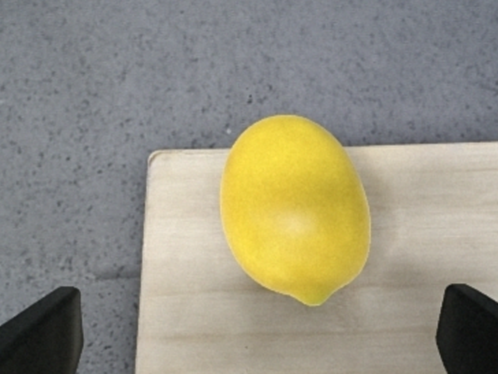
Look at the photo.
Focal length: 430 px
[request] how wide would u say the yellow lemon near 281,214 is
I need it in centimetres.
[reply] 6.3 cm.
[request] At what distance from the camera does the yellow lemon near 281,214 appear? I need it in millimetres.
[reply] 165 mm.
